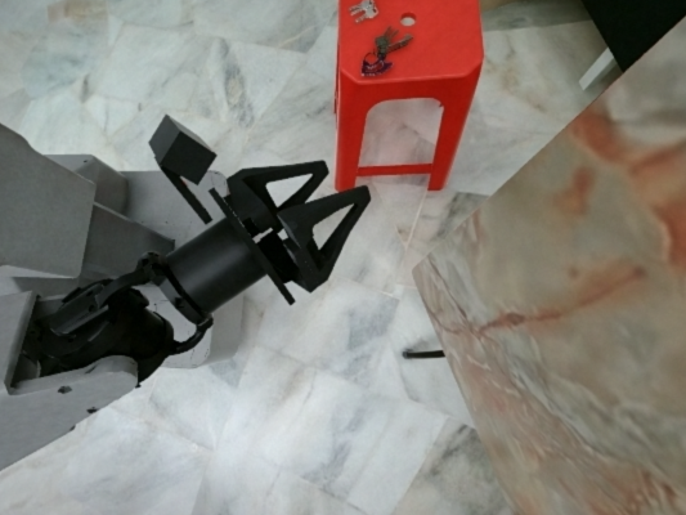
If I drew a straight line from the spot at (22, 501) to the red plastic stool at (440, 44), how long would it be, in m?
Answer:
About 1.65 m, straight-line.
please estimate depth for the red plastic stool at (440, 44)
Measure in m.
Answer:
Maybe 0.67 m.
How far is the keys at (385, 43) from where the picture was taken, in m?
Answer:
Approximately 0.66 m.
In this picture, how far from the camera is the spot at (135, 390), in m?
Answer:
That's 0.97 m.
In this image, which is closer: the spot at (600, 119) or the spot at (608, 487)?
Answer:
The nearer one is the spot at (600, 119).
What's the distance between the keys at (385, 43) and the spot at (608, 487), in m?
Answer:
About 0.75 m apart.
